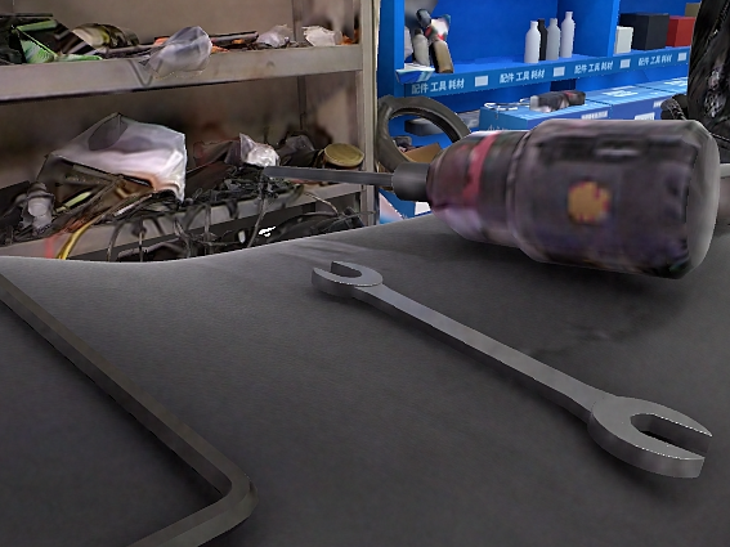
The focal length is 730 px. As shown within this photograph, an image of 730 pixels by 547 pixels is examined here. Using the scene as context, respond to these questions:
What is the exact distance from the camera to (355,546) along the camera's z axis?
0.128 m

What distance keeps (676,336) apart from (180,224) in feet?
5.875

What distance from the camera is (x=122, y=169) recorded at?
1.928 m

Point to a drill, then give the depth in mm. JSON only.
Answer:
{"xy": [622, 178], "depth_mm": 272}

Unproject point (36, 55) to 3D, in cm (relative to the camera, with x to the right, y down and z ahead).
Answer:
(-75.2, -50.0, 173.2)

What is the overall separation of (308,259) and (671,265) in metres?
0.153

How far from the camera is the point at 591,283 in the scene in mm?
309

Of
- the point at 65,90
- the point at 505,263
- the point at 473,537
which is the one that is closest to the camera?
the point at 473,537

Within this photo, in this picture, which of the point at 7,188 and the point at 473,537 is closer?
the point at 473,537

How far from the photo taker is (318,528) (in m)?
0.129

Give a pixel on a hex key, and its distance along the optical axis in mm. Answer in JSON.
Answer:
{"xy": [234, 488], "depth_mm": 119}

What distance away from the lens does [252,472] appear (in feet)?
0.454

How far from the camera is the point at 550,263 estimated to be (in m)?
0.320

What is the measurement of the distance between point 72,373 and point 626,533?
13.0 centimetres

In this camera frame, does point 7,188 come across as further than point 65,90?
Yes

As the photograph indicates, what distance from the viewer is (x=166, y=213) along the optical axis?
1.922 metres

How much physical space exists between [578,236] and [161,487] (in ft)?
0.679

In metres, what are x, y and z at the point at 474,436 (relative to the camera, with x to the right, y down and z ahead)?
(0.028, 0.042, 0.185)

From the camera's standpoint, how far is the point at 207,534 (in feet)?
0.366

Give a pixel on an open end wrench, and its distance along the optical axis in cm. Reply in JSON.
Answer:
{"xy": [623, 433], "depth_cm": 19.0}
